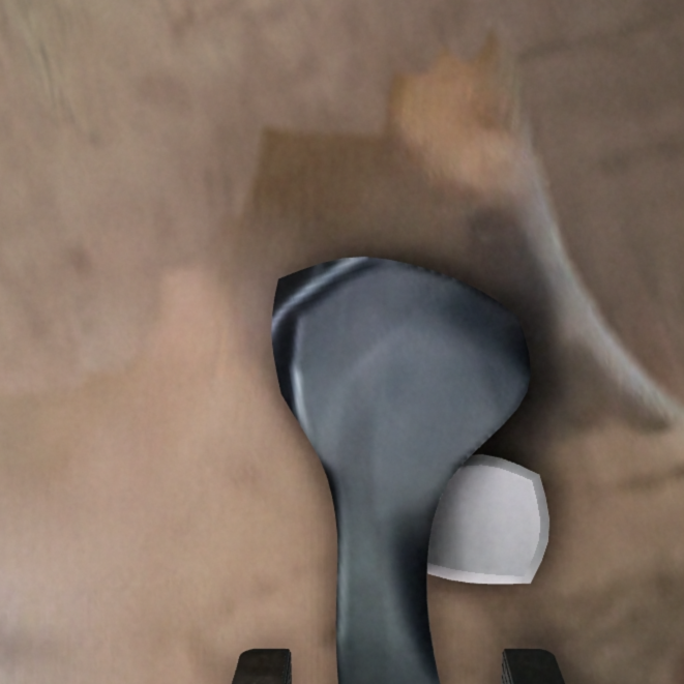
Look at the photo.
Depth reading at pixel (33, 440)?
16.9 cm
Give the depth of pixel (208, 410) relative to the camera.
16.9 cm
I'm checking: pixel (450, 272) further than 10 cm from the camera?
Yes
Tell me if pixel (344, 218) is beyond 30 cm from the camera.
No
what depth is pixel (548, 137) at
17.6 cm
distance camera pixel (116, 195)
17.6 cm
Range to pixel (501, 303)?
16.6 cm
